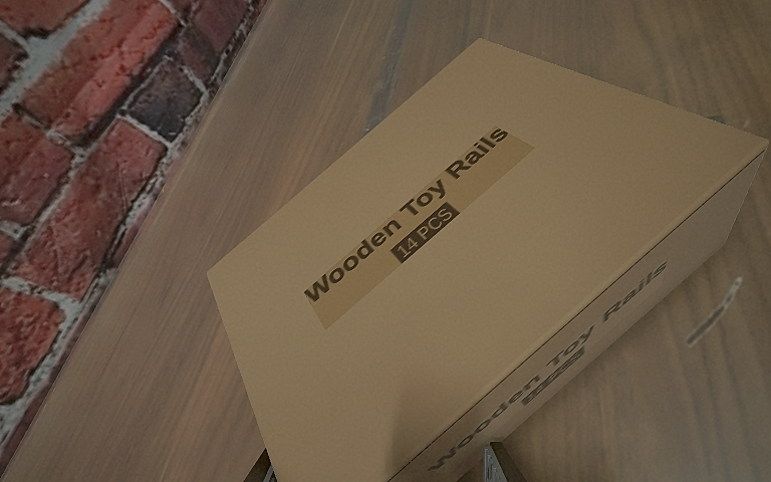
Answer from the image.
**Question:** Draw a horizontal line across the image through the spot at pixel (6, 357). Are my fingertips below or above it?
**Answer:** below

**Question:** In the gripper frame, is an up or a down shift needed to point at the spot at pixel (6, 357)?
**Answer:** down

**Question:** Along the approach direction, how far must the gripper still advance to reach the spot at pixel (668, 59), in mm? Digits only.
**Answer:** 83

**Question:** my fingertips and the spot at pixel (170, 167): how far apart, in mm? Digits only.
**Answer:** 417

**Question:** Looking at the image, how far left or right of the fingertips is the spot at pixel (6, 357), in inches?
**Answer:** left: 12.1

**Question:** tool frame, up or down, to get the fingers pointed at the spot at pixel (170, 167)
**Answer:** up

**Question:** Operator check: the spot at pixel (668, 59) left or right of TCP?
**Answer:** right

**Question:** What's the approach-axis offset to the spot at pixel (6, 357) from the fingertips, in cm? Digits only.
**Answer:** 14.6

